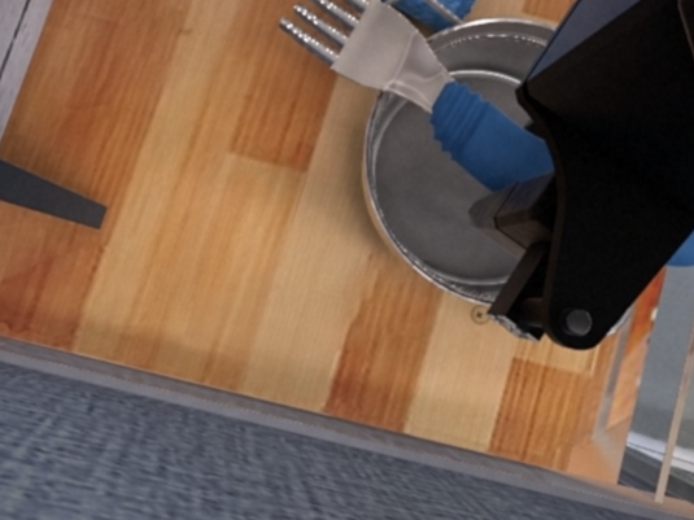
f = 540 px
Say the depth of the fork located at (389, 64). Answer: 16.6 centimetres
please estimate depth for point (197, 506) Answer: 10.9 centimetres
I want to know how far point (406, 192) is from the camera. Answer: 21.3 centimetres
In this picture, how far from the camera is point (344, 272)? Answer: 21.0 centimetres
